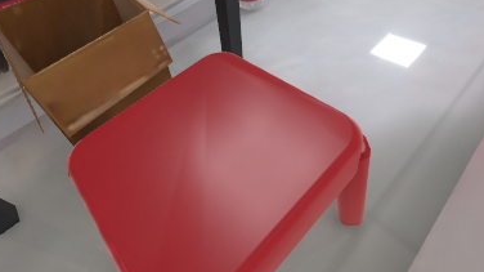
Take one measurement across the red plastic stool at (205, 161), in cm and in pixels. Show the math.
Real size ≈ 25.0 cm
Opposite edges: (157, 88), (276, 268)
Size in pixels = √((276 − 157)² + (268 − 88)²) = 216 px
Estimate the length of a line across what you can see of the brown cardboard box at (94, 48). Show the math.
Real size ≈ 27.8 cm
Opposite edges: (19, 86), (165, 13)
Size in pixels = √((165 − 19)² + (86 − 13)²) = 163 px
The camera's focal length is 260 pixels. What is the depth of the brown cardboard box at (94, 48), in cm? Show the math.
Depth = focal length × real size ÷ size in pixels = 260 × 27.8 ÷ 163 = 44.3 cm
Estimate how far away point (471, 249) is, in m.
0.368
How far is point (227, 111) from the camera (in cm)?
31.3
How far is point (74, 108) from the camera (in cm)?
41.9
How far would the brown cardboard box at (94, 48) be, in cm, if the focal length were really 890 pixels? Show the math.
Depth = focal length × real size ÷ size in pixels = 890 × 27.8 ÷ 163 = 151.8 cm
